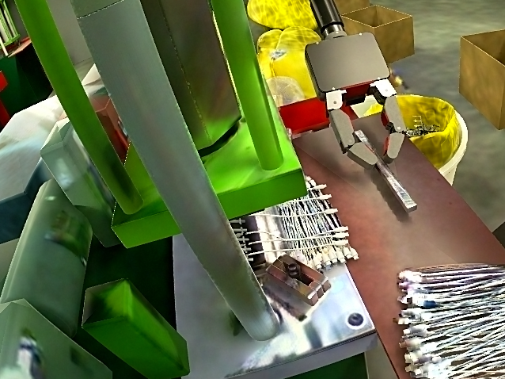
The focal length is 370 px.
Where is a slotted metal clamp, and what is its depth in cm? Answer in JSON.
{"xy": [291, 263], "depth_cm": 51.1}
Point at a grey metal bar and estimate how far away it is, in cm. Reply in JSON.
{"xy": [392, 181], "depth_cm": 61.9}
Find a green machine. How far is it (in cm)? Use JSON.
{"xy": [165, 342], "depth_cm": 40.0}
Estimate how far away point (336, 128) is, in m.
0.656
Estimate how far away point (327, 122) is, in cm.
107.1
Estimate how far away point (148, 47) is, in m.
0.233
